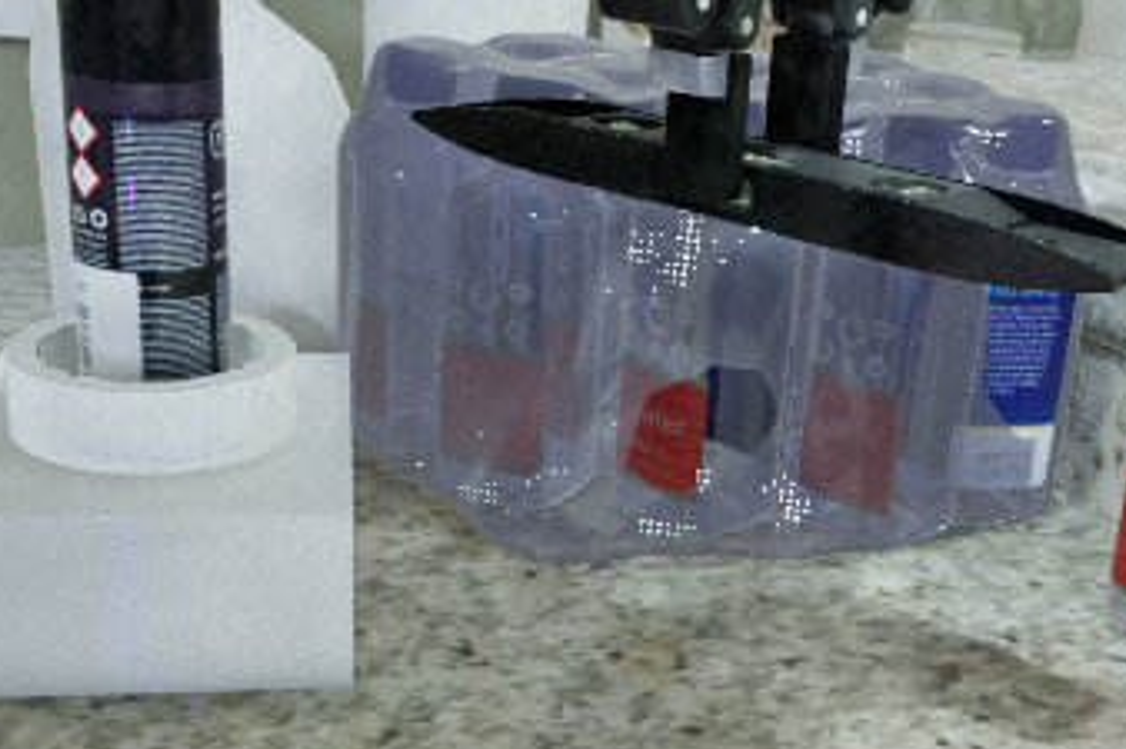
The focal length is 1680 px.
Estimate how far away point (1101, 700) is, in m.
0.614
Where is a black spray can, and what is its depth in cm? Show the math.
Position in the image: (154, 291)
Endpoints: (70, 227), (226, 223)
Apparent size = √((226 − 70)² + (227 − 223)²) = 156 px
Physical size ≈ 5.1 cm
Depth = focal length × physical size ÷ apparent size = 1680 × 5.1 ÷ 156 = 54.9 cm
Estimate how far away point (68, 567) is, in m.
0.539
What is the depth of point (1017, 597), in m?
0.689
